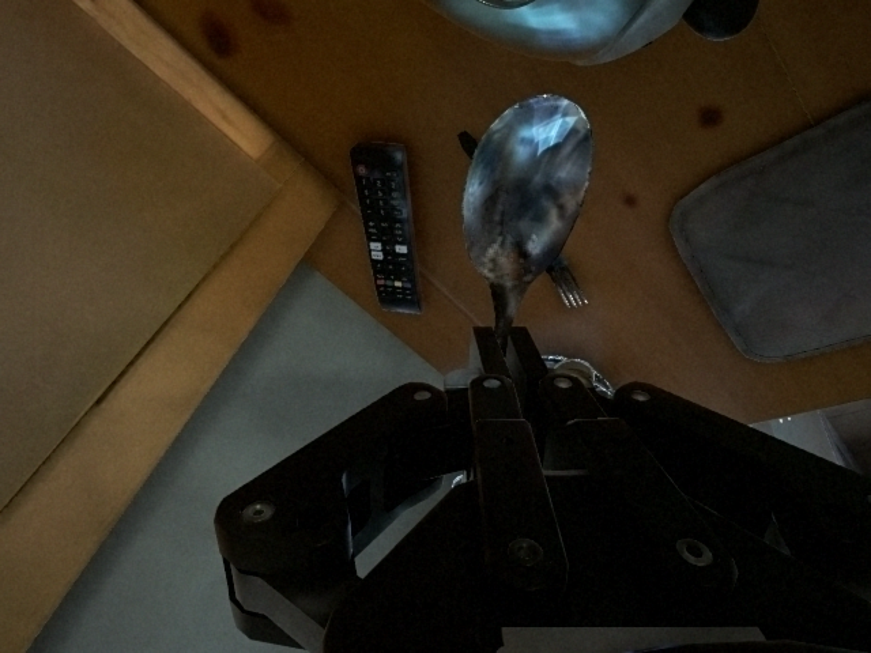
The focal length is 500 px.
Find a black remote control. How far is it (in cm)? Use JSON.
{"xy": [387, 182], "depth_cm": 39.8}
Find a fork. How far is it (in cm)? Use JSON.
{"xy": [560, 261], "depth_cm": 43.9}
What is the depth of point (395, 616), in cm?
7.0
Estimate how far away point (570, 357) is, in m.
0.530
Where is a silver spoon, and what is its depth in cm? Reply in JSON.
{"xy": [528, 218], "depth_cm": 14.9}
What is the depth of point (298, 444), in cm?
43.7
